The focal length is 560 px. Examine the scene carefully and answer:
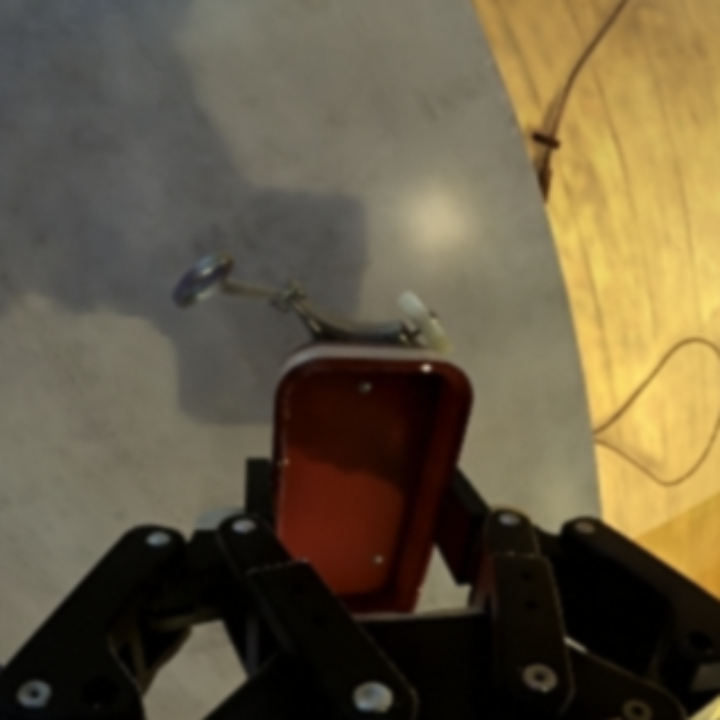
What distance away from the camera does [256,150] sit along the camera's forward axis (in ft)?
0.66

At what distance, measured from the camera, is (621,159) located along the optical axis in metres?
0.99

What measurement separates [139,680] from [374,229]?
182mm

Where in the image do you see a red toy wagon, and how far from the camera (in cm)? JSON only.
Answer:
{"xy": [395, 460], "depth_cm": 16.1}

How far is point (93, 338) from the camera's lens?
0.739 ft

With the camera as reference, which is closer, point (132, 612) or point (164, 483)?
point (132, 612)

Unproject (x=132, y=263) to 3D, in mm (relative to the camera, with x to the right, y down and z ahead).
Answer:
(-92, -40, 214)

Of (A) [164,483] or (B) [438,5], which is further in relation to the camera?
(A) [164,483]

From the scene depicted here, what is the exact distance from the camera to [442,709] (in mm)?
72

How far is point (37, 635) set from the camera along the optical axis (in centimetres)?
7.2

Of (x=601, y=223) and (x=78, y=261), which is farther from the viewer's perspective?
(x=601, y=223)

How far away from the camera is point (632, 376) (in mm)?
1220

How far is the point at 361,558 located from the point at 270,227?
12.9 cm

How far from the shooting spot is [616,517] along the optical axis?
4.699 feet

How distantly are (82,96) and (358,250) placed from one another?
4.97 inches

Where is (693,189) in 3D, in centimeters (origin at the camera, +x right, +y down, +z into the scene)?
(72.2, -37.0, 103.2)

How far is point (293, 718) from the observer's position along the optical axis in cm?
6.8

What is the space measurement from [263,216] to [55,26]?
114 mm
